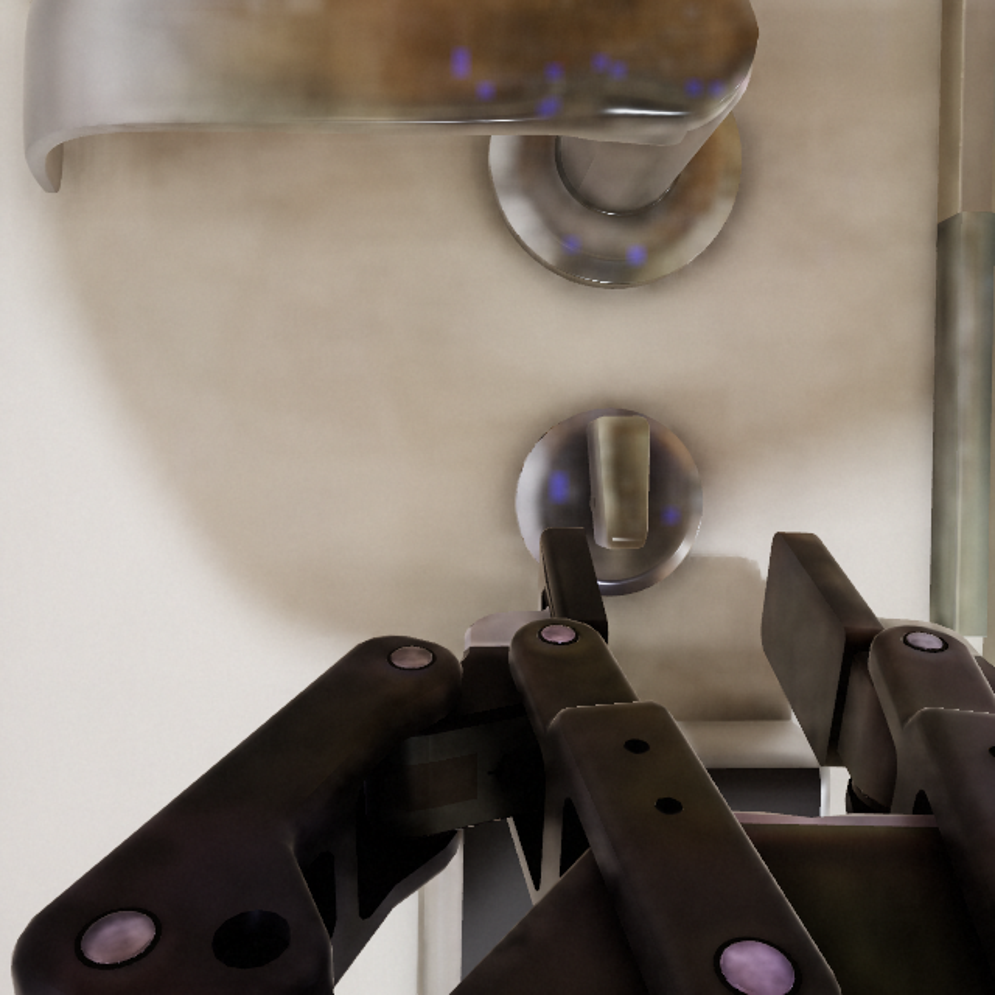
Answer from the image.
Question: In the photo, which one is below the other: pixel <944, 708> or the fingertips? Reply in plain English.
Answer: In the photo, pixel <944, 708> is below the fingertips.

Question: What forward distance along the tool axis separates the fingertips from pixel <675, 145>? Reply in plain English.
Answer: Approx. 0.017 metres.

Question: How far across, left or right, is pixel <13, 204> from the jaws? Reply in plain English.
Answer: About 0.127 metres to the left, I think.

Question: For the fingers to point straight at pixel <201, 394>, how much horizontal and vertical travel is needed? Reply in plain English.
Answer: Roughly 0.090 metres to the left and 0.022 metres up.

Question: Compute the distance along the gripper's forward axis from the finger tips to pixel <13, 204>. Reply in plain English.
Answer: Estimated 0.054 metres.

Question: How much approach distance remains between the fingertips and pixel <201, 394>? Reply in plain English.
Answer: Approx. 0.043 metres.

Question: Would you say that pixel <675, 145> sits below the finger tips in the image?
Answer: No.

